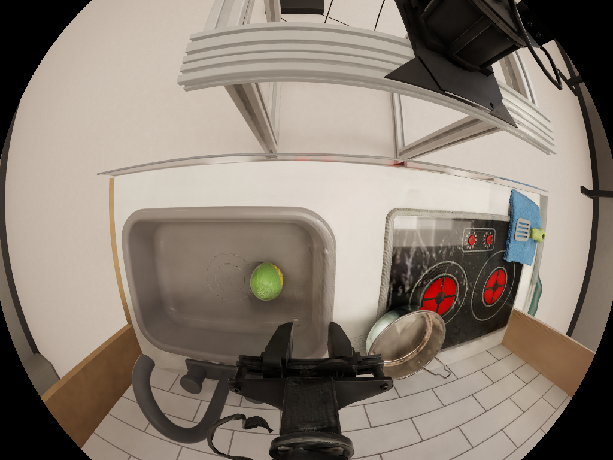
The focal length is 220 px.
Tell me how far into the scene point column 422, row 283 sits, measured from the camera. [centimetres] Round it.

~21 cm

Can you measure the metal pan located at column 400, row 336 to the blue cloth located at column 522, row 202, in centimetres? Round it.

~27 cm

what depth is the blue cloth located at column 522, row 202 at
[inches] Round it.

~8 in

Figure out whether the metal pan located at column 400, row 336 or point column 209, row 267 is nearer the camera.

the metal pan located at column 400, row 336

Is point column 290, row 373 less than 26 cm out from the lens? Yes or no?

yes

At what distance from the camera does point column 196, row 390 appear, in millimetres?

~179 mm

